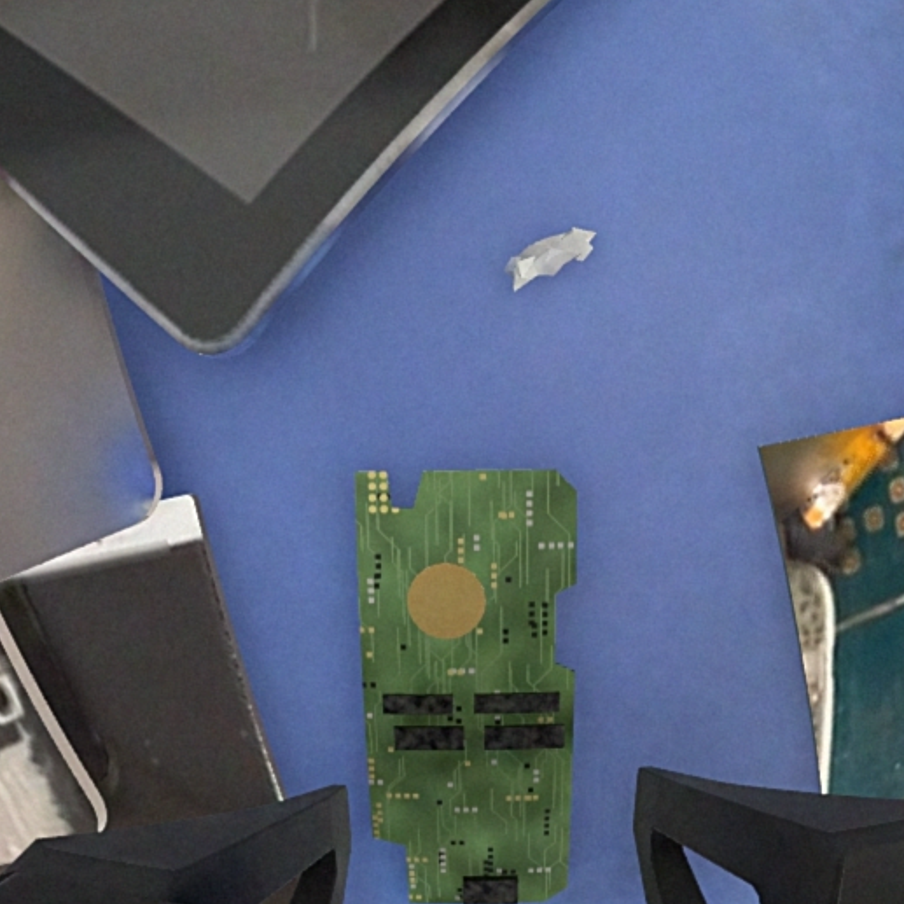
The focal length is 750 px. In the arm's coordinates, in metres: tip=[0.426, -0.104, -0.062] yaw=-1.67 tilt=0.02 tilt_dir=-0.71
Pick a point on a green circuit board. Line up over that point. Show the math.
Green circuit board: pixel (448, 623)
Spot straight below the gripper: (491, 778)
Gap right in the picture ≈ -0.008 m
Gap up in the picture ≈ 0.033 m
Picture right, in the arm's axes = (cos(yaw), sin(yaw)) = (cos(-1.67), sin(-1.67)) = (-0.099, -0.995)
Picture up, in the arm's axes = (-sin(yaw), cos(yaw)) = (0.995, -0.099)
Move = gap right × picture right + gap up × picture up = -0.008 × (-0.099, -0.995) + 0.033 × (0.995, -0.099) = (0.034, 0.005) m
Goal = tip + move = (0.426, -0.104) + (0.034, 0.005) = (0.460, -0.099) m
Distance to move = √(0.034² + 0.005²) = 0.034 m
Lined up already (within 0.02 m)? 0.034 ≥ 0.02, so no
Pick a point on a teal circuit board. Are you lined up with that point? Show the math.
Teal circuit board: pixel (894, 609)
Spot straight below the gripper: (491, 778)
Gap right in the picture ≈ 0.087 m
Gap up in the picture ≈ 0.033 m
Picture right, in the arm's axes = (cos(yaw), sin(yaw)) = (cos(-1.67), sin(-1.67)) = (-0.099, -0.995)
Picture up, in the arm's axes = (-sin(yaw), cos(yaw)) = (0.995, -0.099)
Move = gap right × picture right + gap up × picture up = 0.087 × (-0.099, -0.995) + 0.033 × (0.995, -0.099) = (0.024, -0.090) m
Goal = tip + move = (0.426, -0.104) + (0.024, -0.090) = (0.450, -0.194) m
Distance to move = √(0.024² + (-0.090)²) = 0.093 m
Lined up (within 0.02 m)? 0.093 ≥ 0.02, so no
